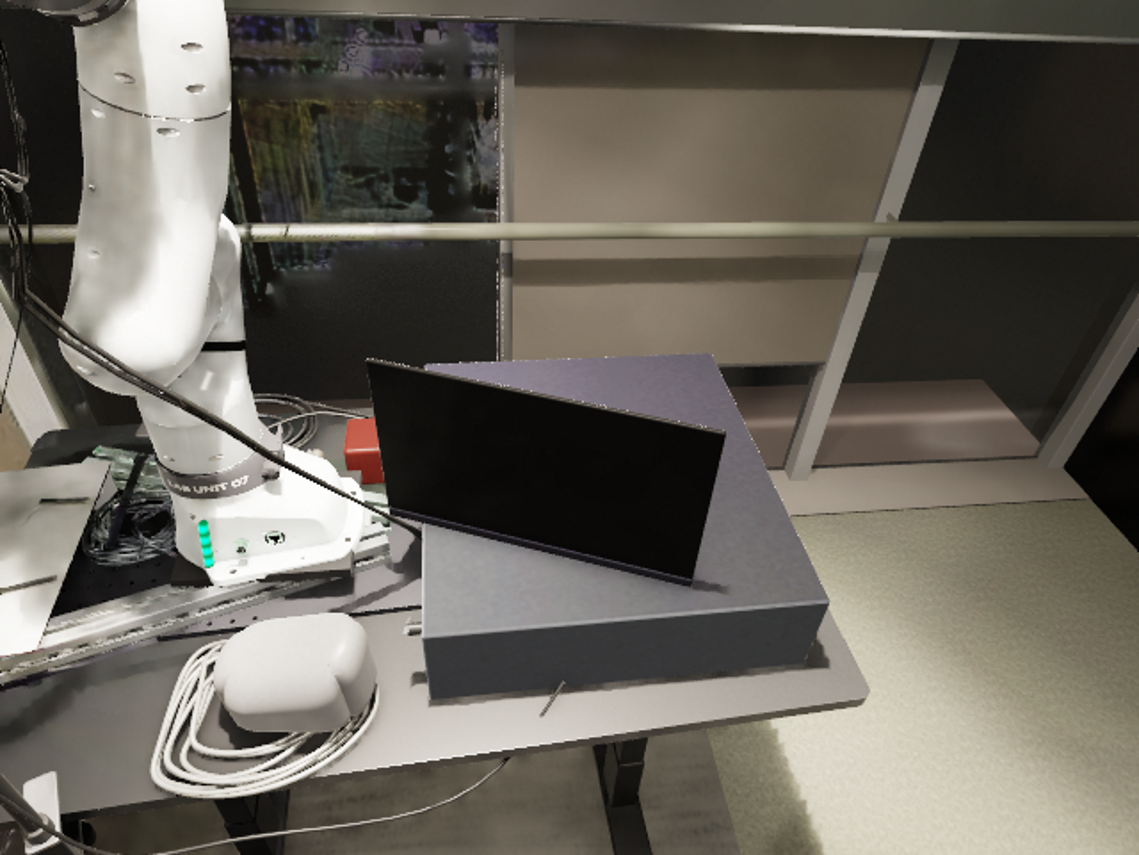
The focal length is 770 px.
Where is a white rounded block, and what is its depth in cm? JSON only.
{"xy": [283, 693], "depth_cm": 74.9}
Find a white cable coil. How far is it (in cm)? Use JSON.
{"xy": [347, 734], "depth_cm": 80.9}
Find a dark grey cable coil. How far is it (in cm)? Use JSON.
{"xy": [166, 545], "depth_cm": 97.4}
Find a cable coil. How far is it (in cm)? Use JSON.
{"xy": [273, 396], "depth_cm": 122.6}
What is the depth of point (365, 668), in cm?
78.5
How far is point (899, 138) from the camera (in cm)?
180.2
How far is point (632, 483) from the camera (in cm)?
76.1
